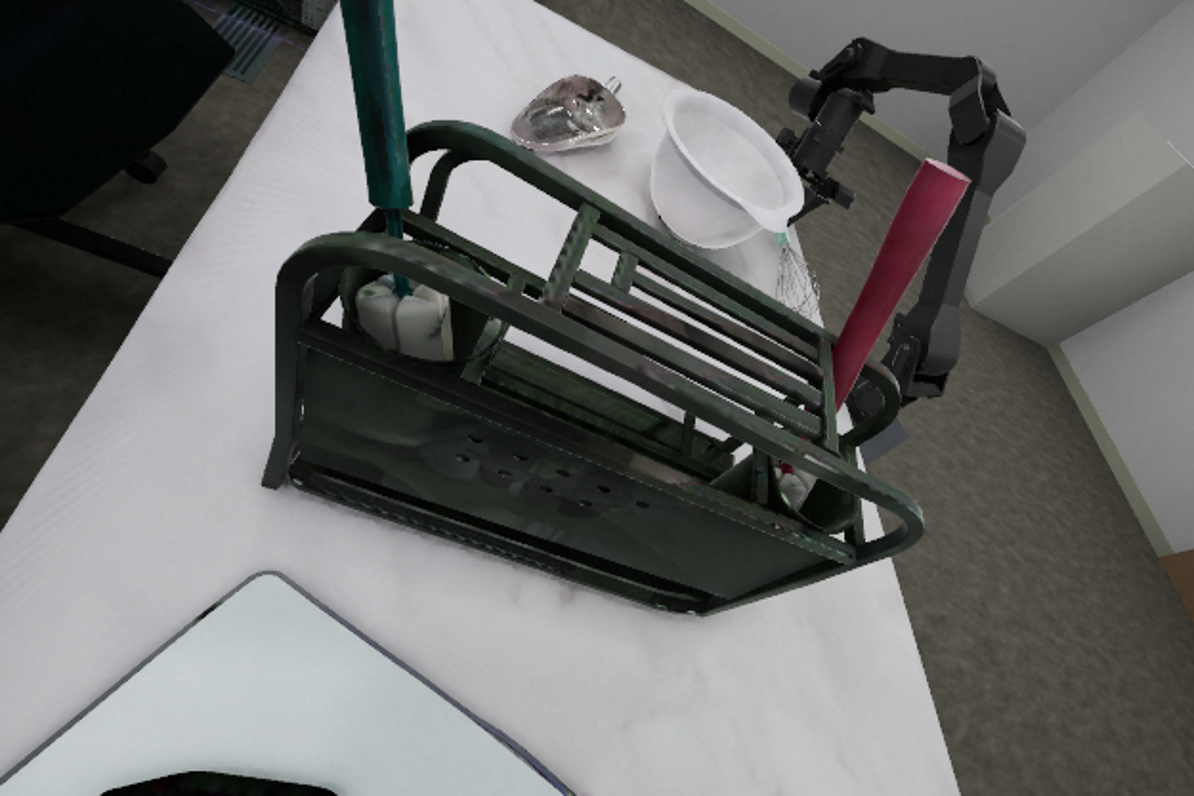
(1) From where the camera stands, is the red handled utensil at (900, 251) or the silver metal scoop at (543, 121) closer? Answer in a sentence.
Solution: The red handled utensil is in front.
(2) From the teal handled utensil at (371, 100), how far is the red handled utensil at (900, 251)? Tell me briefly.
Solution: ~24.3cm
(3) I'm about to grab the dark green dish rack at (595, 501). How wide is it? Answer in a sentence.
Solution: It measures about 35.0cm.
